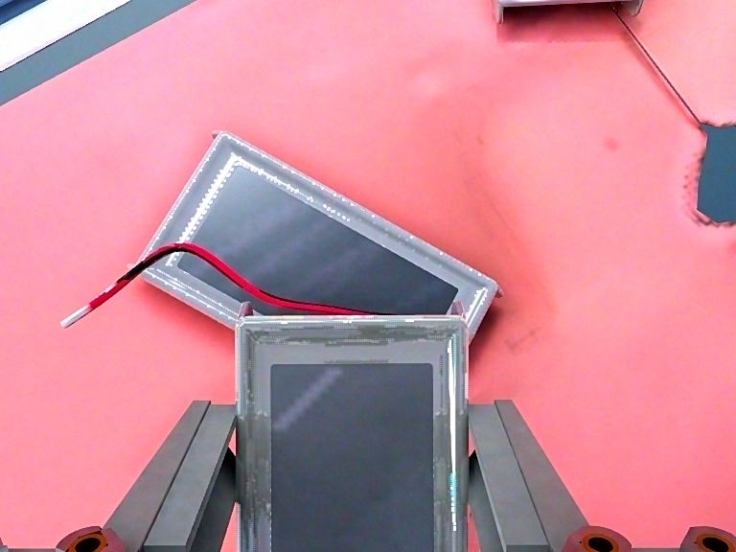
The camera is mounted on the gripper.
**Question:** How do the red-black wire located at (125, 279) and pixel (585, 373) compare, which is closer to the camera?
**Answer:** The red-black wire located at (125, 279).

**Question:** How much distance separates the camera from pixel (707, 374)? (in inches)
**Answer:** 10.1 inches.

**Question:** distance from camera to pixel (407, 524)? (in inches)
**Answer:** 6.8 inches.

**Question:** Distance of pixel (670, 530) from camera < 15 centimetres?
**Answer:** No.

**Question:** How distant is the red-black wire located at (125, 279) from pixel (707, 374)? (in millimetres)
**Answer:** 208 millimetres.

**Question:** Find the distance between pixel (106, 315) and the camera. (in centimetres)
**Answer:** 24.1 centimetres.

